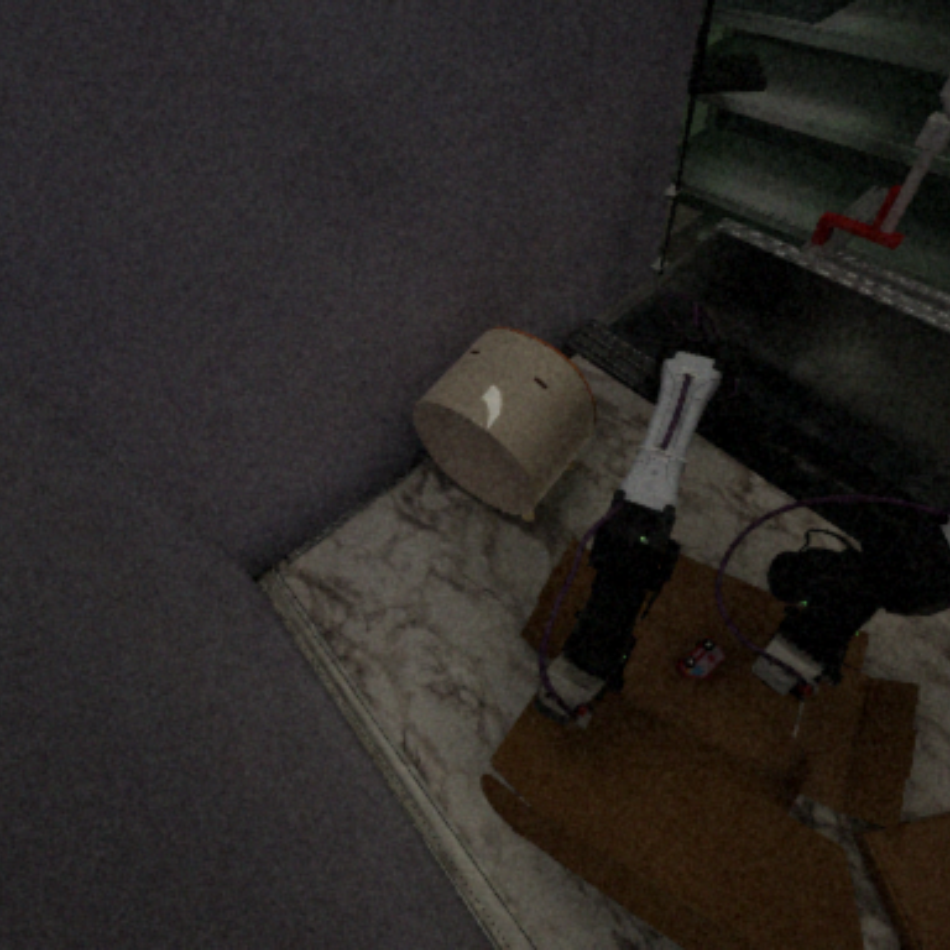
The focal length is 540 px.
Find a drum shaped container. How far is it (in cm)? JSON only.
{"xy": [508, 444], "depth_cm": 71.1}
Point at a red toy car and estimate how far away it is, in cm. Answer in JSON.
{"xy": [711, 654], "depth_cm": 73.7}
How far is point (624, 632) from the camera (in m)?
0.53
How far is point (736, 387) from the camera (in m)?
1.02
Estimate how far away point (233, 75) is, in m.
0.50
